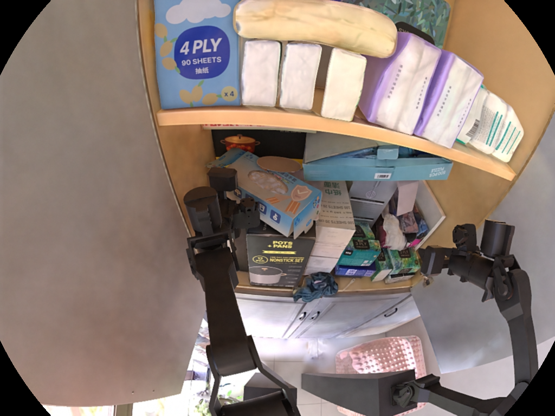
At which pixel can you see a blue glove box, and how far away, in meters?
(301, 196), 0.485 meters

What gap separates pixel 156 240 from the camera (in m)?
0.338

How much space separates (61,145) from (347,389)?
101.1 centimetres

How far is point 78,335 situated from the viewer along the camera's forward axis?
146 mm

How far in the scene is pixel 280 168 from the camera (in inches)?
21.44

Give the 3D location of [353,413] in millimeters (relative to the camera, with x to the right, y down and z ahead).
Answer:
(500, 1356, 865)

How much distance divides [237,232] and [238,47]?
15.57 inches

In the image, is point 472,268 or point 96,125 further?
point 472,268

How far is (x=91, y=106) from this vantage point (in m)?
0.148

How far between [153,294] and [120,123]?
30.9 cm

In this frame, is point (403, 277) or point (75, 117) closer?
point (75, 117)

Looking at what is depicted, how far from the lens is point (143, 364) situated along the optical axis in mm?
281

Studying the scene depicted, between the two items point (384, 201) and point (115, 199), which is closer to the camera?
point (115, 199)

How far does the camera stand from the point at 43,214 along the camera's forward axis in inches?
4.46

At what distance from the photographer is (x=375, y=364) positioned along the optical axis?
3.113ft

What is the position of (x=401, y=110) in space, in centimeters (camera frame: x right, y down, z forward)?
(17.8, -14.0, 24.6)

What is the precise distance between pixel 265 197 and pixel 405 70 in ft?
1.206

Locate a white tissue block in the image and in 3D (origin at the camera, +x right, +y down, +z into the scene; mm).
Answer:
(340, 101), at (85, -143, 251)

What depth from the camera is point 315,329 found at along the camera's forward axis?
1.198m
